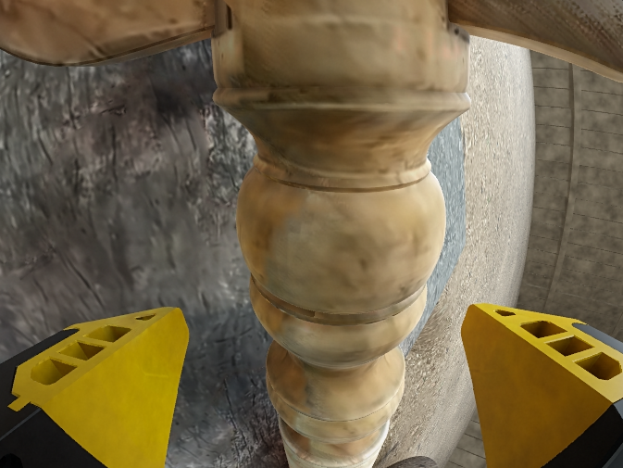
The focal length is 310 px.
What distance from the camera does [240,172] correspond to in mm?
188

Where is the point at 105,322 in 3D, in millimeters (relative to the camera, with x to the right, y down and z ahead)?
(-60, 26, 74)

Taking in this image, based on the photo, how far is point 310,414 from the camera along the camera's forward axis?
0.127m

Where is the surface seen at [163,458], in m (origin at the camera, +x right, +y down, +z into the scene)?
(-0.046, 0.069, 0.070)

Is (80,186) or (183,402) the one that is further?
(183,402)

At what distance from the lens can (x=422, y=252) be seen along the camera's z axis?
8.5 cm

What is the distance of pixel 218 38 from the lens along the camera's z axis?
6.5cm

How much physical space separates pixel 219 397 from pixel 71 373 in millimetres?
184

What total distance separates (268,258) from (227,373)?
0.523 ft

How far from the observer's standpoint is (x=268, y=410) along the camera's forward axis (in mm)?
244

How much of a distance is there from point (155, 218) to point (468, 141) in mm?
704

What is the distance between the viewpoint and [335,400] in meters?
0.128

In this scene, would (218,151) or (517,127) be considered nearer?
(218,151)

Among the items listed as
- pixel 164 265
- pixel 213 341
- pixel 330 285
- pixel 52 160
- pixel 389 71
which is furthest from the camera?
pixel 213 341

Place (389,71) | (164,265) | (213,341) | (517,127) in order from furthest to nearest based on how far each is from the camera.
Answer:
(517,127), (213,341), (164,265), (389,71)

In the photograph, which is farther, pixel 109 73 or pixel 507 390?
pixel 109 73

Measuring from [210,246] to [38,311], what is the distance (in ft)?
0.361

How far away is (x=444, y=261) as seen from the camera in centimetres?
50.4

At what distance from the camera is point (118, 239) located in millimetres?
139

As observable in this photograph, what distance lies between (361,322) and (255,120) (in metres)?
0.067

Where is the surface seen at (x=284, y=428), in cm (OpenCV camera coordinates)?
(-1.9, 13.2, 18.1)

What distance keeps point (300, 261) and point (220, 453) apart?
0.234 m

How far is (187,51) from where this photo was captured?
0.473 feet
